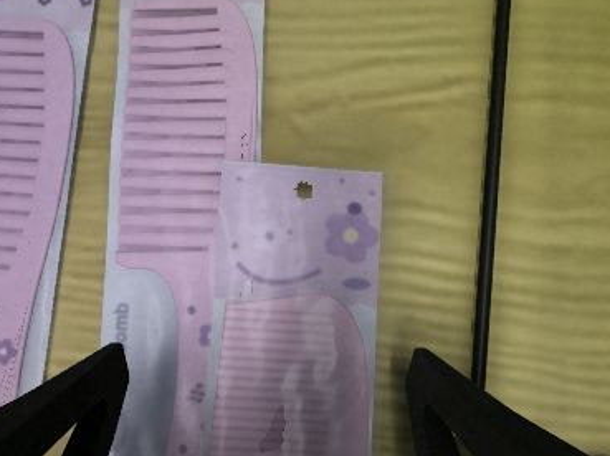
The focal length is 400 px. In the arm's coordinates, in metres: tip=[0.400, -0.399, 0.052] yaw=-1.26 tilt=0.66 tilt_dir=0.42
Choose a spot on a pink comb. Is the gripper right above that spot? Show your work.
Pink comb: at (311, 374)
Where the gripper would land: (275, 352)
Error right in the image ≈ 0.012 m
Error up in the image ≈ -0.007 m
Image right, in the arm's axes = (cos(yaw), sin(yaw)) = (cos(-1.26), sin(-1.26)) = (0.306, -0.952)
Image up, in the arm's axes = (-sin(yaw), cos(yaw)) = (0.952, 0.306)
Move = error right × image right + error up × image up = 0.012 × (0.306, -0.952) + (-0.007) × (0.952, 0.306) = (-0.003, -0.014) m
New position = tip + move = (0.400, -0.399) + (-0.003, -0.014) = (0.397, -0.413) m
Distance to move = √((-0.003)² + (-0.014)²) = 0.014 m
Lined up (within 0.02 m)? 0.014 < 0.02, so yes
